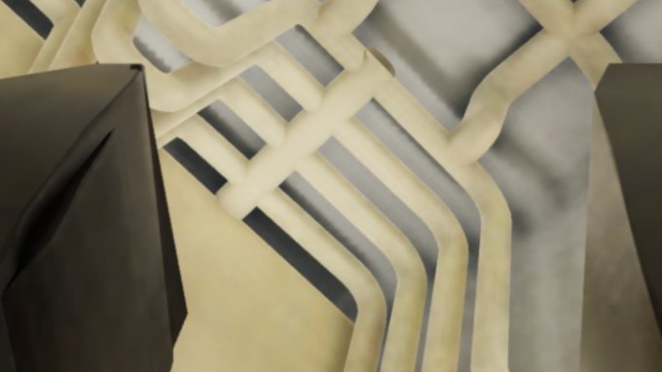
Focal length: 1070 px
alignment offset from the gripper axis to the yellow dish rack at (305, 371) - 1.7 centimetres to the left, 5.2 centimetres down
distance, fingertips to the surface at (290, 64) - 6.9 centimetres
the surface at (563, 113) left-right relation to gripper - Right
the yellow dish rack distance along gripper axis - 5.1 centimetres
tool tip to the surface at (563, 113) along axis - 8.0 centimetres
